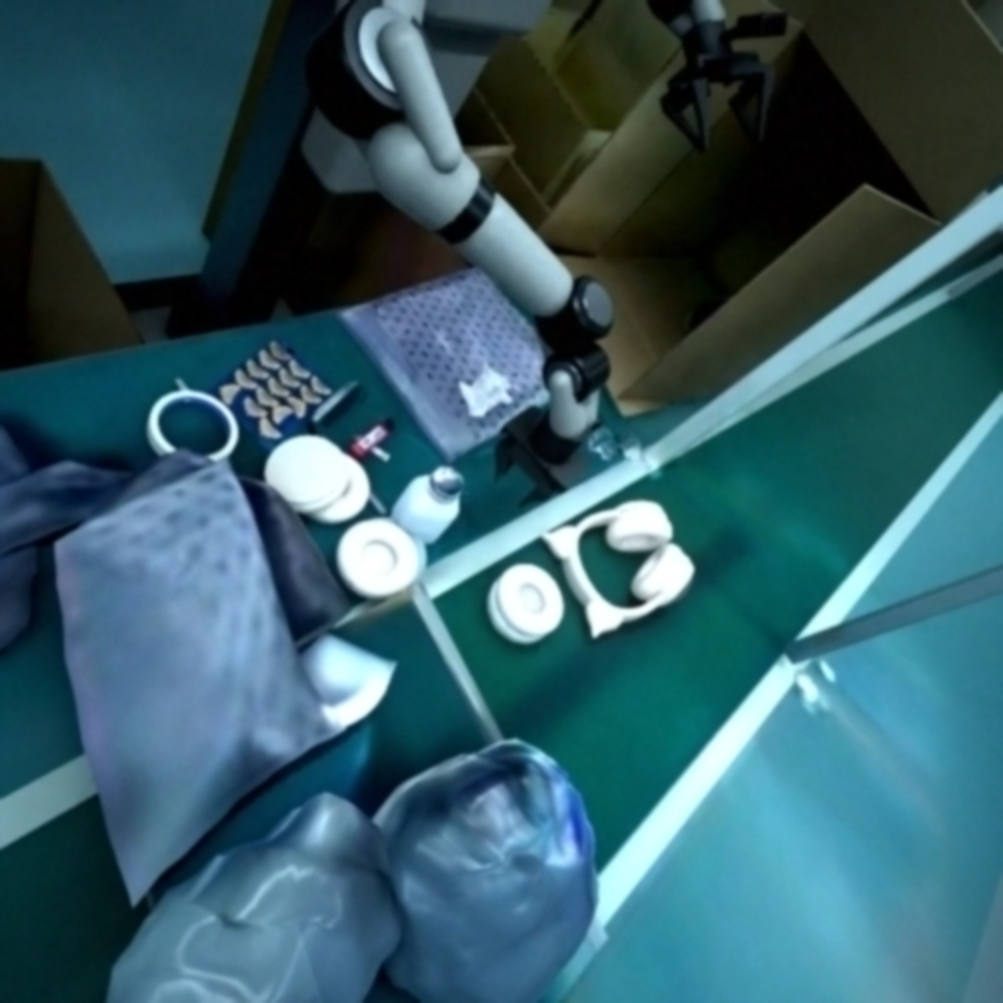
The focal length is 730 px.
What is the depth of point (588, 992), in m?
0.782
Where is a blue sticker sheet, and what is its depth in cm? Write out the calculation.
Location: (268, 386)
Endpoints: (244, 362), (305, 422)
Apparent size = sqrt((305 - 244)^2 + (422 - 362)^2) = 86 px
Physical size: about 10.4 cm
Depth = focal length * physical size / apparent size = 730 * 10.4 / 86 = 88.3 cm
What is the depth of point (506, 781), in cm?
61.4
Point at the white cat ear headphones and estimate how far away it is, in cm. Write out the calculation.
Location: (677, 569)
Endpoints: (599, 512), (645, 613)
Apparent size = sqrt((645 - 599)^2 + (613 - 512)^2) = 111 px
Physical size: about 15.8 cm
Depth = focal length * physical size / apparent size = 730 * 15.8 / 111 = 103.9 cm
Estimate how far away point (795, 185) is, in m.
1.465
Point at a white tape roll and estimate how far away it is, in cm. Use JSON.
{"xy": [228, 422], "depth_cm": 83.7}
